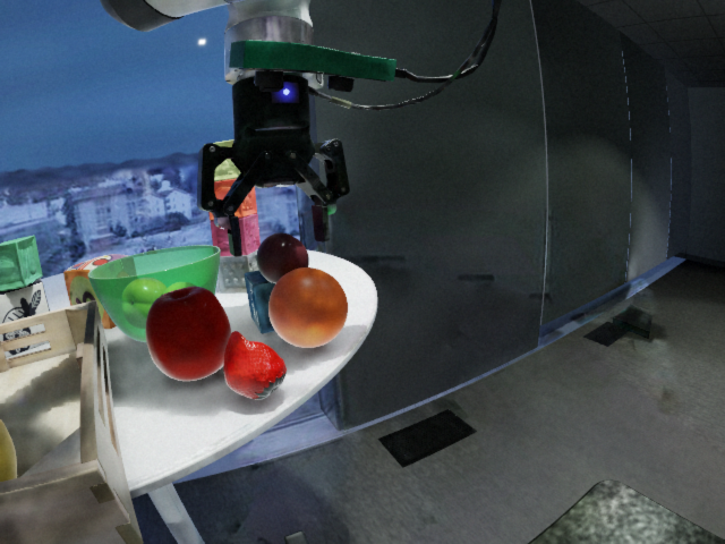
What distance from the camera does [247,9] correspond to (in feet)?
0.86

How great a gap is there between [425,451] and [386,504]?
14.17 inches

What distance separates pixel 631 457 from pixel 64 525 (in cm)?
192.8

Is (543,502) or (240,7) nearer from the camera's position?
(240,7)

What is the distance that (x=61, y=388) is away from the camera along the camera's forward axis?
24.8cm

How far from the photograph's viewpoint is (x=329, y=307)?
12.09 inches

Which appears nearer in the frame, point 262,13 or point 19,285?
point 262,13

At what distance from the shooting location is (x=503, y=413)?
5.819ft

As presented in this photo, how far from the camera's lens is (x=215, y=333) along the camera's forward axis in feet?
0.89

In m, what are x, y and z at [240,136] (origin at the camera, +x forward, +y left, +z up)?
(0.307, 0.109, 0.121)

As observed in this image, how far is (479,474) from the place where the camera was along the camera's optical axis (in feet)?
4.53

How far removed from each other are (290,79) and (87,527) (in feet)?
1.13

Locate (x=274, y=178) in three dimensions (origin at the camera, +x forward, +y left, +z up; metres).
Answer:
(0.332, 0.081, 0.086)

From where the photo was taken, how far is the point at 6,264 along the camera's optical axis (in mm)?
292

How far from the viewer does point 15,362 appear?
0.27m

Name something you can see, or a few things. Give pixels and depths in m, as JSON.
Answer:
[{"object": "orange", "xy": [315, 297], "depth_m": 0.303}, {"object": "red apple", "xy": [187, 315], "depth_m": 0.260}, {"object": "small red fruit", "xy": [257, 370], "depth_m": 0.233}]

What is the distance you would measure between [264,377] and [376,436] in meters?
1.65

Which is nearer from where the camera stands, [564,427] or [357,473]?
[357,473]
